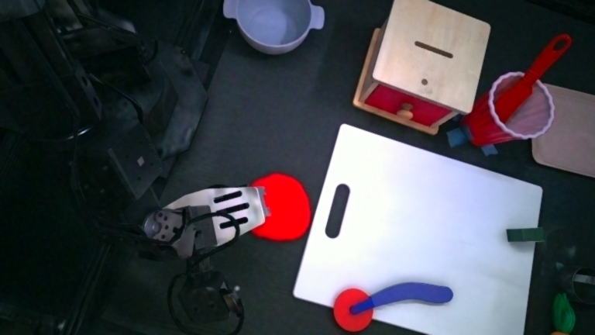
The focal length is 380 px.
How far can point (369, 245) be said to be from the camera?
1.882ft

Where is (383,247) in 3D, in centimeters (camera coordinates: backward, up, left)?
(-57.6, -12.3, -13.2)

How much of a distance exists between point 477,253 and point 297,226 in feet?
0.950

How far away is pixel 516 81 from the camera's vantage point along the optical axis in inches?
22.08

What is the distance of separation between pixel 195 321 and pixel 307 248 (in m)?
0.204

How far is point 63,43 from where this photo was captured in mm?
233

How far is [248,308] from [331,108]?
33.2cm

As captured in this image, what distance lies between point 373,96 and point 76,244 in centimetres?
48.0

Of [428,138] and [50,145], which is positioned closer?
[50,145]

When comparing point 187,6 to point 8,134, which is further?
point 187,6

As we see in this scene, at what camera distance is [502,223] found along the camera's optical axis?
23.98 inches

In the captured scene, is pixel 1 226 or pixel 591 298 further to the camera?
pixel 591 298

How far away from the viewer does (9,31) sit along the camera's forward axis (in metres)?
0.207

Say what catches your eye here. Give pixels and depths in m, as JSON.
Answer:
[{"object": "red utensil", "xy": [500, 108], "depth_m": 0.584}, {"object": "toy cutter", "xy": [354, 301], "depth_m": 0.547}, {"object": "wooden box", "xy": [438, 55], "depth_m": 0.535}, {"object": "steel biscuit cutter", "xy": [589, 298], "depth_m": 0.594}]

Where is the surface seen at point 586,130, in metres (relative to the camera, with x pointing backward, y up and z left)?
(-0.666, 0.065, -0.512)

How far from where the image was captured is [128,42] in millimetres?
401

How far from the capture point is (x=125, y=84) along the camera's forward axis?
1.518ft

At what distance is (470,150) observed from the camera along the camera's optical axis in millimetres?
632
